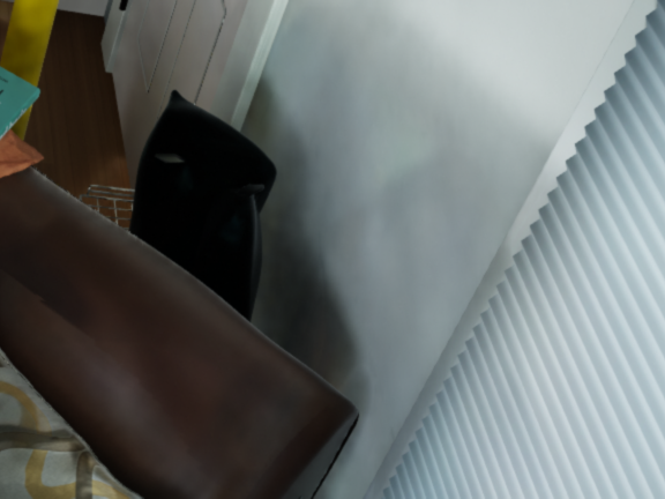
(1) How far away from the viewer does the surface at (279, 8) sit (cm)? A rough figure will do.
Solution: 247 cm
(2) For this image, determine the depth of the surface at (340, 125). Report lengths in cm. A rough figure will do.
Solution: 220 cm
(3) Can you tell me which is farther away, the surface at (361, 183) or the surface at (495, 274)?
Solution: the surface at (361, 183)
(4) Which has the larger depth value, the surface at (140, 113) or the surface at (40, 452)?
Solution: the surface at (140, 113)
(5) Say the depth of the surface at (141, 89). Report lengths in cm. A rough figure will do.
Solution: 333 cm
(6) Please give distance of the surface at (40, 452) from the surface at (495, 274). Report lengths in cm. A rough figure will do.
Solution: 56 cm
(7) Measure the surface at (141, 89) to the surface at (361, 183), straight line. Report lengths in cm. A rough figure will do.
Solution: 135 cm
